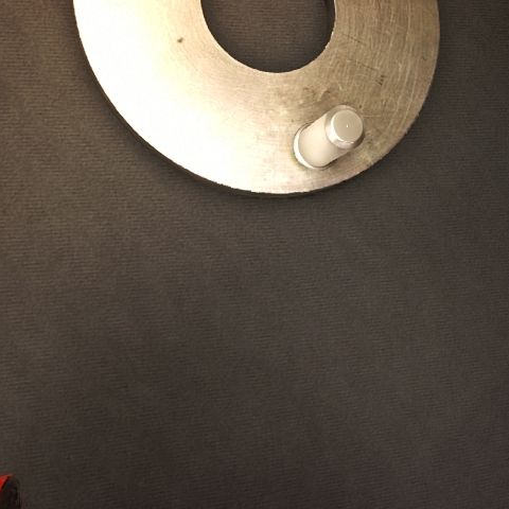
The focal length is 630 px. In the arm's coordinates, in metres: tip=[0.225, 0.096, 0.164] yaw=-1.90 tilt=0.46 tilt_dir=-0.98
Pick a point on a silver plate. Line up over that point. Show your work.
Silver plate: at (169, 59)
Going straight down, the gripper lands at: (175, 407)
Offset right in the image ~ -0.003 m
Offset up in the image ~ 0.117 m
Image right, in the arm's axes = (cos(yaw), sin(yaw)) = (cos(-1.90), sin(-1.90)) = (-0.323, -0.946)
Image up, in the arm's axes = (-sin(yaw), cos(yaw)) = (0.946, -0.323)
Move = offset right * image right + offset up * image up = -0.003 * (-0.323, -0.946) + 0.117 * (0.946, -0.323) = (0.112, -0.035) m
Target = tip + move = (0.225, 0.096) + (0.112, -0.035) = (0.337, 0.061) m
Length of the move = sqrt(0.112**2 + (-0.035)**2) = 0.117 m
Lined up before moving (within 0.02 m)? 0.117 >= 0.02, so no
